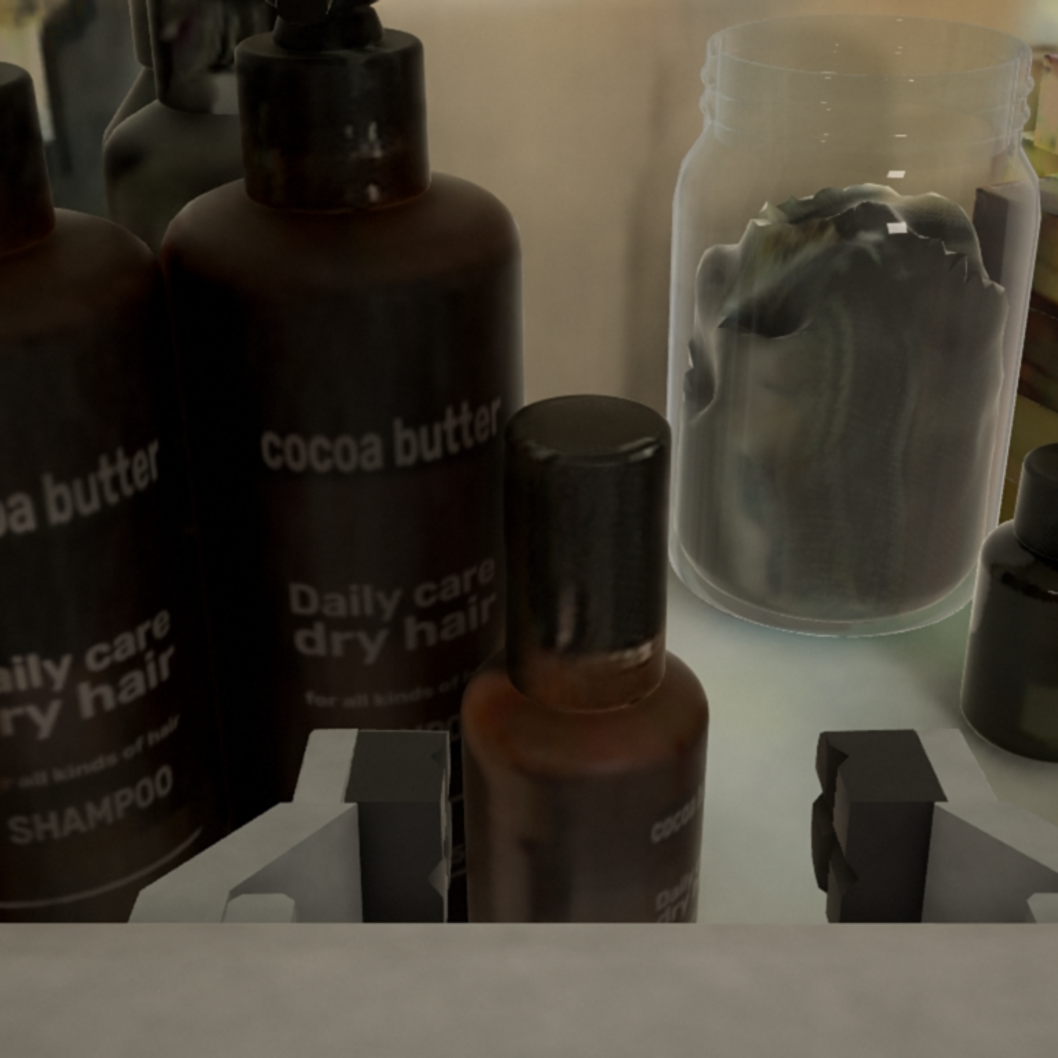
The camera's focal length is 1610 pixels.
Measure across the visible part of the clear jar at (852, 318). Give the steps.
True size ≈ 18.6 cm
Opposite edges: (842, 636), (863, 15)
Size in pixels = sqrt((863 - 842)^2 + (636 - 15)^2) = 621 px
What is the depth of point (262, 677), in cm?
29.3
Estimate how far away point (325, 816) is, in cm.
15.3
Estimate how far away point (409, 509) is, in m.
0.275
